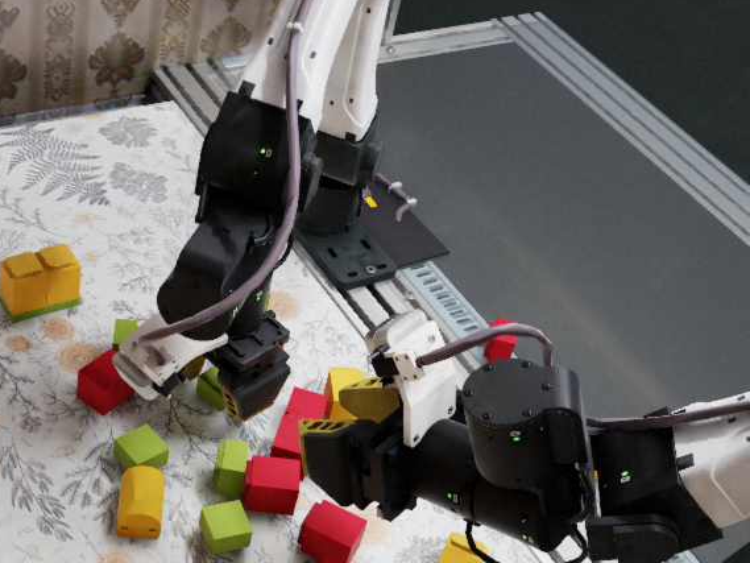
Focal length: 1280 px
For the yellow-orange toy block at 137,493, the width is 1.3in.
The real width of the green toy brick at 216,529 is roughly 1.4in.
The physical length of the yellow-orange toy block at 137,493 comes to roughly 2.1in.
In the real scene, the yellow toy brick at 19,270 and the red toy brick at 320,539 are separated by 14.1in, point to point.
